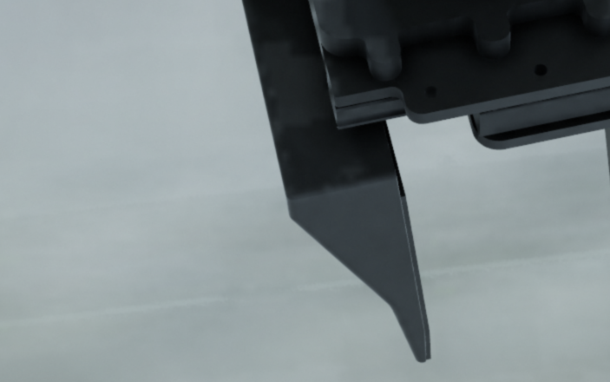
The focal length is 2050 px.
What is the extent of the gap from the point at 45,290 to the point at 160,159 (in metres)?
0.052

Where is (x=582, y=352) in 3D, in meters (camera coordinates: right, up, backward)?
(0.079, -0.046, -0.586)

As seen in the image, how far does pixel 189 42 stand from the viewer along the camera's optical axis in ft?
1.995

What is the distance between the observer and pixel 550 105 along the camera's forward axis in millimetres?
369

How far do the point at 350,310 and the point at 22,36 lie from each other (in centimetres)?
12.5

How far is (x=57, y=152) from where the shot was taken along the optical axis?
619 millimetres

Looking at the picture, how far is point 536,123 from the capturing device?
37.4cm

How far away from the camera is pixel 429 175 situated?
62.7 cm

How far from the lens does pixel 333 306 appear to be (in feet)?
2.003

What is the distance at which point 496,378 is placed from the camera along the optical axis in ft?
1.904

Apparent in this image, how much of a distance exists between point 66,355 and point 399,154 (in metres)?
0.117

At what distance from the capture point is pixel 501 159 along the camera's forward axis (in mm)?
627

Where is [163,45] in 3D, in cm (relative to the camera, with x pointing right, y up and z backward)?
(-4.2, 4.3, -60.8)

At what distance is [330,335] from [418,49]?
0.241m

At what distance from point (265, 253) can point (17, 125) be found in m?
0.083

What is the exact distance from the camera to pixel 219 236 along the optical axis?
24.54 inches

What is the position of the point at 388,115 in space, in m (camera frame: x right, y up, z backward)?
(0.015, 0.014, -0.373)

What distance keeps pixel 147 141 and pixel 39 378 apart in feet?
0.257
